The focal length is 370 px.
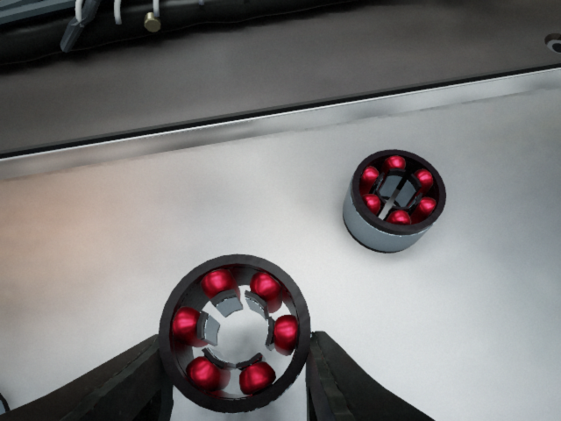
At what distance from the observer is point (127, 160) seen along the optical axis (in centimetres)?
17.3

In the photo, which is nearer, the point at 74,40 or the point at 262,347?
the point at 262,347

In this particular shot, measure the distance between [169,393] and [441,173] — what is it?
5.59 inches

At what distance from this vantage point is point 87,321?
0.467 ft

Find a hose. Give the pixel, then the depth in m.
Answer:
(68, 37), 0.164 m

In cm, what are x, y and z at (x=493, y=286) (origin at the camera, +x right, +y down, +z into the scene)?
(8.4, 3.0, 14.9)

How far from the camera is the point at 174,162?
172mm

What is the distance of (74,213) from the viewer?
16.1 cm

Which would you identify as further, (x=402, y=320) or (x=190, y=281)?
(x=402, y=320)

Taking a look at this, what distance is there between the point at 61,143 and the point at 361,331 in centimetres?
14.4

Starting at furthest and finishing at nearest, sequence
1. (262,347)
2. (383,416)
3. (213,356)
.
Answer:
(262,347) → (213,356) → (383,416)

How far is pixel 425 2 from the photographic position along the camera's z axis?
0.649 feet

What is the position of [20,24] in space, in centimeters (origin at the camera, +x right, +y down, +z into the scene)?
(-11.3, -8.0, 16.2)

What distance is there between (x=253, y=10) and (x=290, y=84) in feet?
0.14

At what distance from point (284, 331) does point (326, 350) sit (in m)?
0.01

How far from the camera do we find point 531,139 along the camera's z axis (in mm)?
179

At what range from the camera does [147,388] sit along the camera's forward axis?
0.08 m

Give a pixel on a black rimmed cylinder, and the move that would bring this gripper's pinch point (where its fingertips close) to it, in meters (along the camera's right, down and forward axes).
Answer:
(180, 367), offset (-0.012, -0.001, -0.013)

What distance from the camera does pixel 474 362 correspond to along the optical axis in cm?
13.7
